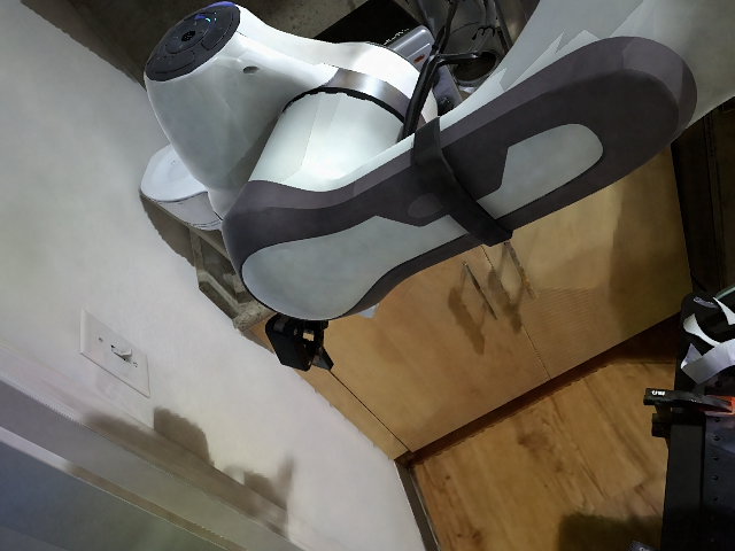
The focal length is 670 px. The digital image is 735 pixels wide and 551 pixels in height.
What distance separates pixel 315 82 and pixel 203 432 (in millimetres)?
626

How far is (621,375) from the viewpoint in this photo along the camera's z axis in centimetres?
174.1

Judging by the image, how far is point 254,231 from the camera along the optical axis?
347mm

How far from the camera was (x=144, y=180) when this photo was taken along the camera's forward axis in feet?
3.697

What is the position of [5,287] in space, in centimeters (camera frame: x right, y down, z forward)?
(-36.4, 1.2, 67.0)

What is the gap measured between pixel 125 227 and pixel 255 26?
0.686 metres

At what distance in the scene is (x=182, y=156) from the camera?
1.443ft

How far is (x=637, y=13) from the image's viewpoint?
9.40 inches

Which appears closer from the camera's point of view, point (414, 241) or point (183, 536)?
point (414, 241)

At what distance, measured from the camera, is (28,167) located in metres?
0.839

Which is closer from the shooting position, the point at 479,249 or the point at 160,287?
the point at 160,287

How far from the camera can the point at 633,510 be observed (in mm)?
1545

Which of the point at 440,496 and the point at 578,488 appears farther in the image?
the point at 440,496

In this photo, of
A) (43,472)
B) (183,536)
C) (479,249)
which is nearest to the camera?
(43,472)

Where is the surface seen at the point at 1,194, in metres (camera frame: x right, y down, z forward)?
(-0.413, -0.091, 0.752)

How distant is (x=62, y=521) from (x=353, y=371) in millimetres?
773

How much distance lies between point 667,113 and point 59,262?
0.719m

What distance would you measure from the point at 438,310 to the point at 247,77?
104.5cm

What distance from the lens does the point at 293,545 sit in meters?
0.963

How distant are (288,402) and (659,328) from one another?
41.69 inches

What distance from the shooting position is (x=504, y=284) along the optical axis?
4.583 feet

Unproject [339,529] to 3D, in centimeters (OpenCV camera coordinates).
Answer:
(-4.9, 44.0, 115.4)

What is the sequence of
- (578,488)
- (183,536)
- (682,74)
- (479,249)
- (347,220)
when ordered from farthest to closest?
1. (578,488)
2. (479,249)
3. (183,536)
4. (347,220)
5. (682,74)
